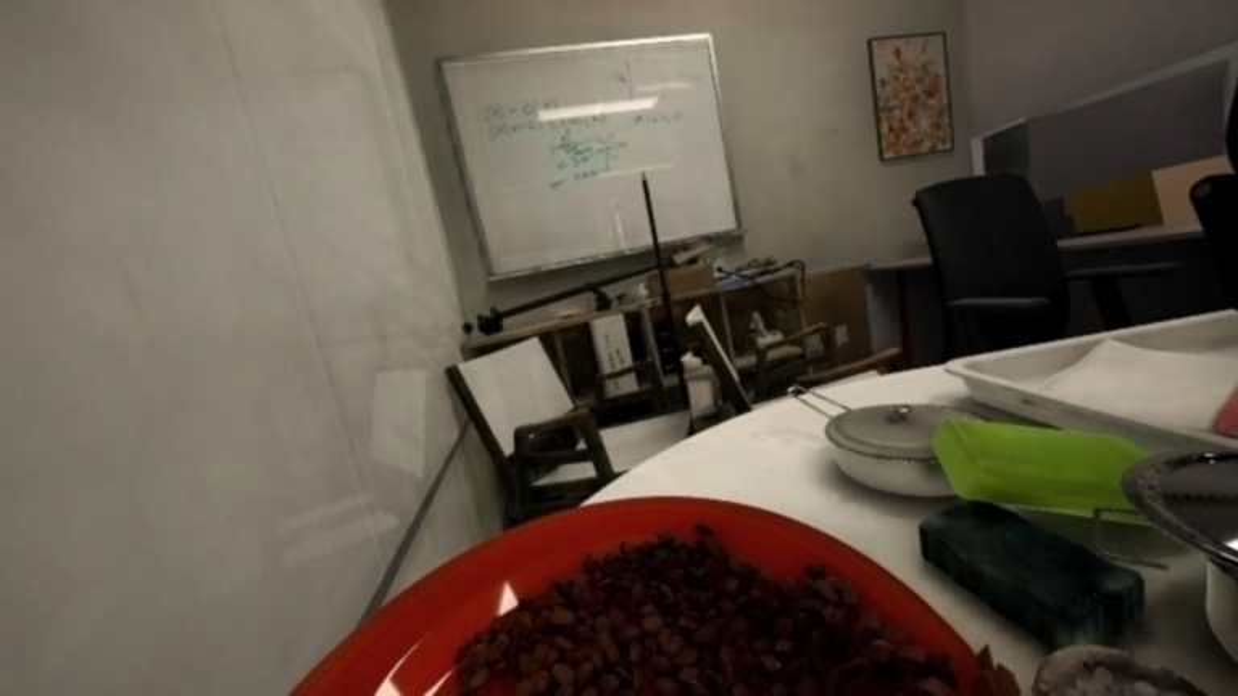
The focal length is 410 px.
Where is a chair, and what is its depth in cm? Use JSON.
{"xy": [531, 374], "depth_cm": 146.0}
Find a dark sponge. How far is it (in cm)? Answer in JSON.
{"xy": [1109, 595], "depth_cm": 14.8}
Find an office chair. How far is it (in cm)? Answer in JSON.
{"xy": [1013, 281], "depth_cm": 136.6}
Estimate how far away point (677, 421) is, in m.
1.34
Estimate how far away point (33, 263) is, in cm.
24.1
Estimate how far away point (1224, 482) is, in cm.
15.6
